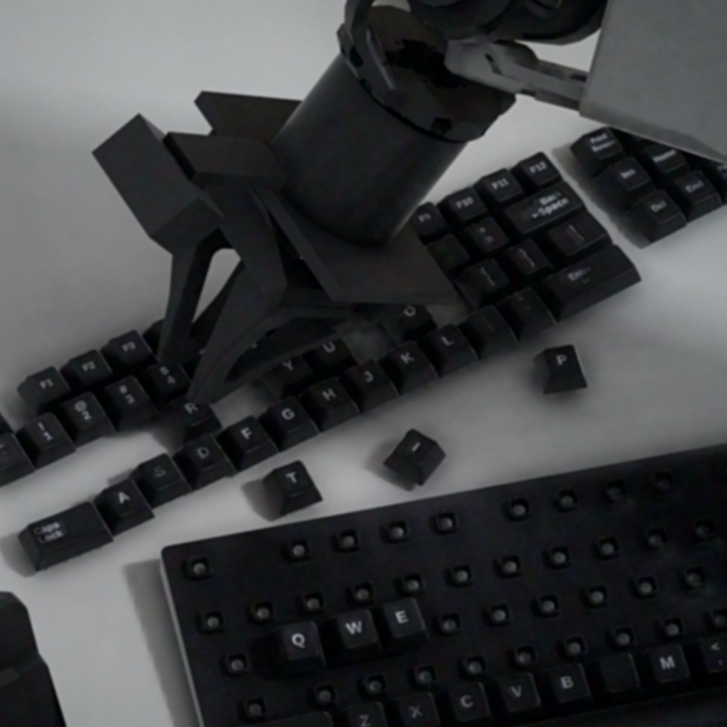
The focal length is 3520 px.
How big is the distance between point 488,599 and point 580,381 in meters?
0.111

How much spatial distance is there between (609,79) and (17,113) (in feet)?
1.116

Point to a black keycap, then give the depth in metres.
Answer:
(44,533), 1.321 metres

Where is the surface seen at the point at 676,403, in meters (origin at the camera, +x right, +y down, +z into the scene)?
(0.124, 0.016, 1.389)

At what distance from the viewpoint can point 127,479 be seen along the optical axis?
1337 mm

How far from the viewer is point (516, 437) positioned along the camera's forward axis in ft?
4.513

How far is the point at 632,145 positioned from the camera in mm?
1449

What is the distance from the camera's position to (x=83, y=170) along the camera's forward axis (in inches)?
56.68

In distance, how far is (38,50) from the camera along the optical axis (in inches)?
58.09

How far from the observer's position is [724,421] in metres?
1.386

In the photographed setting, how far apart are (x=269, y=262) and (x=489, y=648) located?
16.6 centimetres

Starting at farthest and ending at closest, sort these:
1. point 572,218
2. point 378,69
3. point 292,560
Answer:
point 572,218
point 292,560
point 378,69

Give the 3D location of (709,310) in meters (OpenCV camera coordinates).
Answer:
(0.139, -0.021, 1.417)

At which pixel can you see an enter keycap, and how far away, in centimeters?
(616,267), 140.9 centimeters

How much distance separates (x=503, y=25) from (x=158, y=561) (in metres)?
0.260

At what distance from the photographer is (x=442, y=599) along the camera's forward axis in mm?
1314

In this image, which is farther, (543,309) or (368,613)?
(543,309)

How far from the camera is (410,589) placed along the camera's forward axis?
1314 mm
